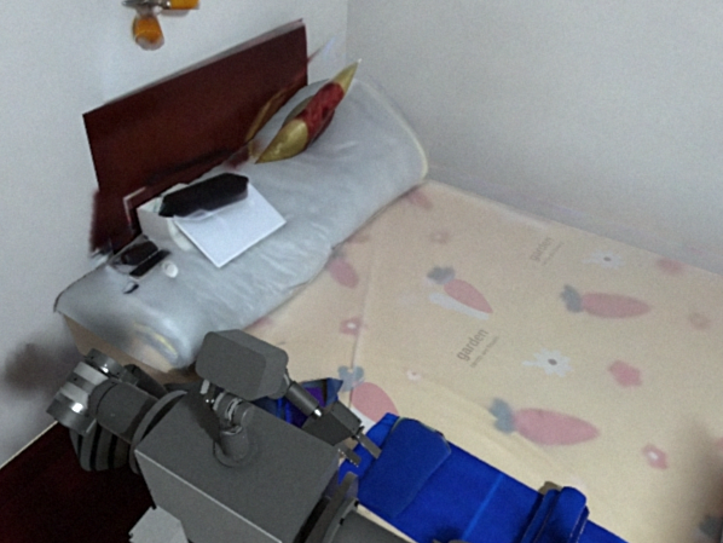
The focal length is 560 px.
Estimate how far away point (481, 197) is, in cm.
241.9
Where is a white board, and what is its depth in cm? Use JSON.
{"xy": [229, 231], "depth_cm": 196.0}
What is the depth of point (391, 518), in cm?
137.2
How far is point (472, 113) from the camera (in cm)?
272.2
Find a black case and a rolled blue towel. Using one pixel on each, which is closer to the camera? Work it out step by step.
Black case: pixel (208, 197), depth ≈ 200.1 cm
Rolled blue towel: pixel (567, 507), depth ≈ 129.7 cm
Comparison: 129.7 < 200.1
Answer: rolled blue towel
